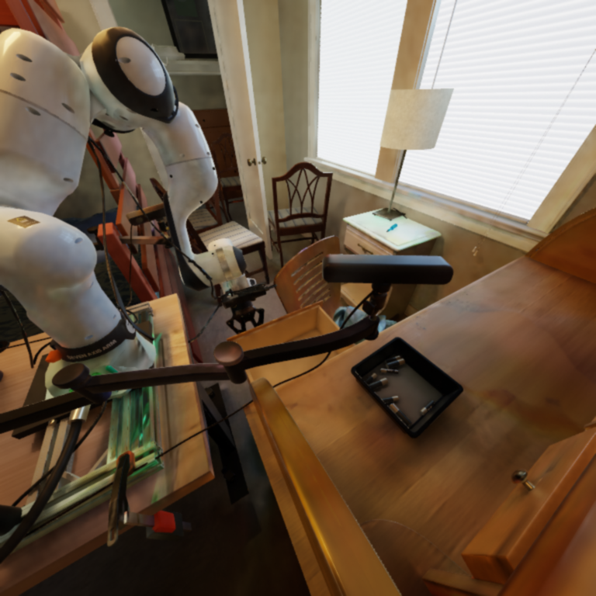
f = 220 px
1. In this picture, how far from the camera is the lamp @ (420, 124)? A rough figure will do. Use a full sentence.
From the look of it, the lamp @ (420, 124) is 1.05 m from the camera.
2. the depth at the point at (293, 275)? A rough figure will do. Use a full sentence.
The camera's distance to the point at (293, 275) comes out to 0.91 m.
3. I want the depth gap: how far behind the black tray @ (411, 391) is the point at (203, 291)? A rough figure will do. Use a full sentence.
The extra depth of the point at (203, 291) over the black tray @ (411, 391) is 1.53 m.
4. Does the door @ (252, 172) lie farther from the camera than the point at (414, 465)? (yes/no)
Yes.
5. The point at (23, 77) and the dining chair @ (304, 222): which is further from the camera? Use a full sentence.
Comparing the point at (23, 77) with the dining chair @ (304, 222), the object at greater depth is the dining chair @ (304, 222).
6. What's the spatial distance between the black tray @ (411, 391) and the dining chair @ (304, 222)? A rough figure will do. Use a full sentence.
The 3D distance between the black tray @ (411, 391) and the dining chair @ (304, 222) comes to 1.74 m.
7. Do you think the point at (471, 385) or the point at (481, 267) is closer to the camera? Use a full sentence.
From the camera's viewpoint, the closer of the point at (471, 385) and the point at (481, 267) is the point at (471, 385).
